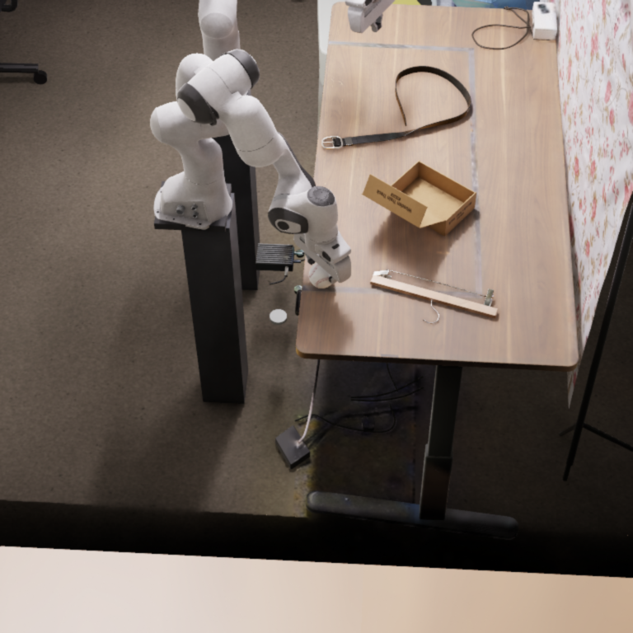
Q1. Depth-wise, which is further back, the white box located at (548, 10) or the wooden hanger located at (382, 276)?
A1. the white box

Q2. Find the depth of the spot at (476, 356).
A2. 11.3 feet

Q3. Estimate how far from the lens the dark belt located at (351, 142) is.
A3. 13.0 feet

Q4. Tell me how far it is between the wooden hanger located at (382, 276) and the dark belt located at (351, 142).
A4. 1.8 feet

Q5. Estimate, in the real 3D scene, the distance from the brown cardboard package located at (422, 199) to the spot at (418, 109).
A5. 1.3 feet

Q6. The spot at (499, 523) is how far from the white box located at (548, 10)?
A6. 5.5 feet

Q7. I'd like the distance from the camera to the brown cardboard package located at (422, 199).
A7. 12.5 feet

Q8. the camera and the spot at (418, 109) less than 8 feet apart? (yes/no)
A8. no

